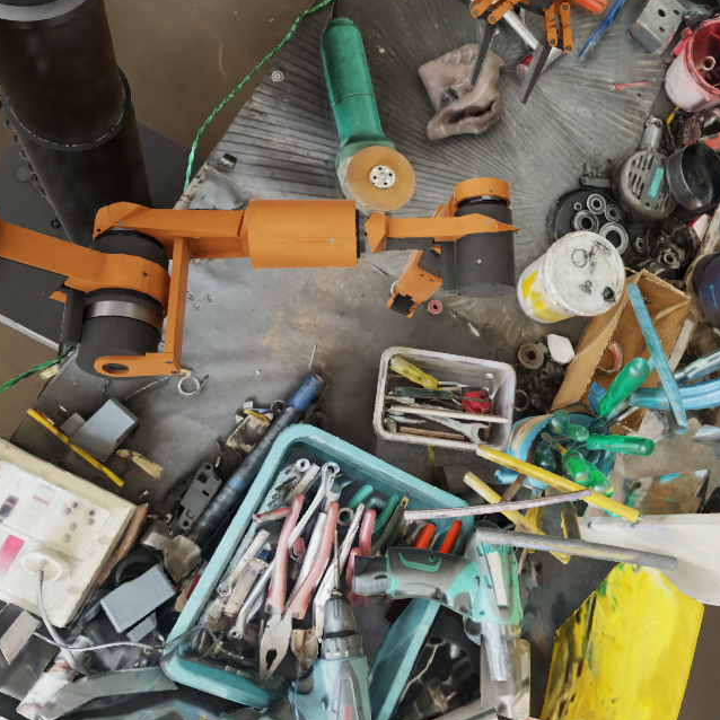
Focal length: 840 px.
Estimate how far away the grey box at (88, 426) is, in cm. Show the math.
Physical size ≈ 6.6 cm
Opposite edges: (73, 444), (113, 397)
Apparent size = sqrt((113 - 73)^2 + (444 - 397)^2) = 62 px
Depth = focal length * physical size / apparent size = 840 * 6.6 / 62 = 89.4 cm
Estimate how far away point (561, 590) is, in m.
1.098
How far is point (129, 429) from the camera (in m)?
0.953
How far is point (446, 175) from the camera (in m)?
1.151
